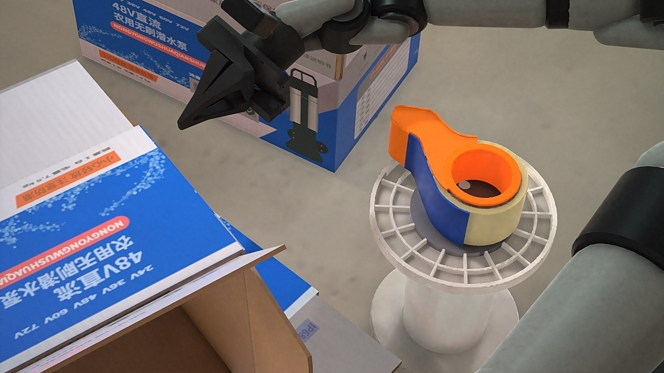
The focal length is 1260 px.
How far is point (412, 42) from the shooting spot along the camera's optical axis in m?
1.690

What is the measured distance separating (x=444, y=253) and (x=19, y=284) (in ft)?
1.557

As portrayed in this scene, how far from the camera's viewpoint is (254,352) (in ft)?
3.592

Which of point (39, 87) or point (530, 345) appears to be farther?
point (39, 87)

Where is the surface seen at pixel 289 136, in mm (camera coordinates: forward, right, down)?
(1618, -55, -64)

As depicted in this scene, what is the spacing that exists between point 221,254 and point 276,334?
0.252 ft

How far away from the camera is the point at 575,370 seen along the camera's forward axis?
2.266 feet

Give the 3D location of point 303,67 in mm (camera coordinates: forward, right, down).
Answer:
(1502, -34, -142)

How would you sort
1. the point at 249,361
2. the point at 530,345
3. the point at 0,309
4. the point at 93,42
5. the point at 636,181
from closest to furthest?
the point at 530,345
the point at 636,181
the point at 0,309
the point at 249,361
the point at 93,42

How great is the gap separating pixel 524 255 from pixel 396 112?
7.84 inches

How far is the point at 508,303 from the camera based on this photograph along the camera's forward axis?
1.498 m

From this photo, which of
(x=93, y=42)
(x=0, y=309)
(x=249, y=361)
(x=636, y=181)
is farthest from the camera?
(x=93, y=42)

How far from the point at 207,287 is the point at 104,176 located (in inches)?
8.86

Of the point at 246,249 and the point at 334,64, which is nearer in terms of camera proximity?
the point at 246,249

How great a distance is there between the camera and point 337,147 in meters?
1.592

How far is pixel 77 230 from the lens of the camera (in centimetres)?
101.5

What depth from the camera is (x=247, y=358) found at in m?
1.125

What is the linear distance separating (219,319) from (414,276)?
0.227 meters

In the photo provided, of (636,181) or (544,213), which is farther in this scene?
(544,213)

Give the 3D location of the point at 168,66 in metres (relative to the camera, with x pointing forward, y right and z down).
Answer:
(1.648, -0.214, -0.157)

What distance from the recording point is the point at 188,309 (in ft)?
4.030

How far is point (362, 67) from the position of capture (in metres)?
1.541

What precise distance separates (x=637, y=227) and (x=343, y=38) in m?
0.579
